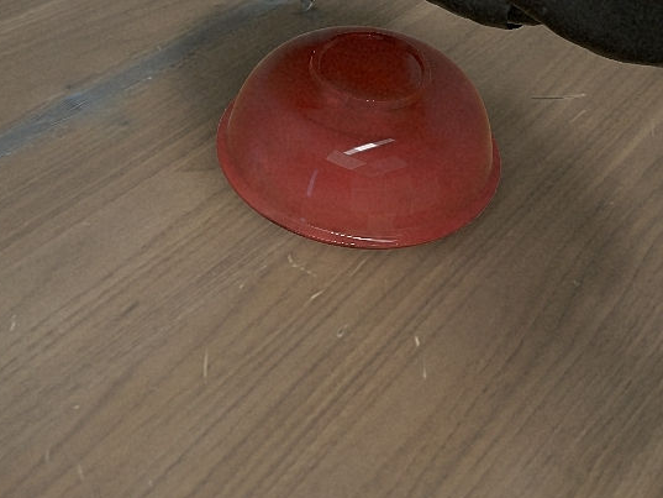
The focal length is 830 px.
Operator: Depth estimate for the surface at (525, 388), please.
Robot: 37.1 centimetres
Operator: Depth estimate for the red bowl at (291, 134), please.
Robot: 41.4 centimetres
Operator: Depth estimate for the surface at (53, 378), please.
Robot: 35.4 centimetres
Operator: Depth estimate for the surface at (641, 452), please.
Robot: 35.3 centimetres
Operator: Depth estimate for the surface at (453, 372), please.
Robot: 37.4 centimetres
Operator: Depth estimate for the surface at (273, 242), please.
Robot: 41.9 centimetres
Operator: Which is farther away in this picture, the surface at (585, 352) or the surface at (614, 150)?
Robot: the surface at (614, 150)
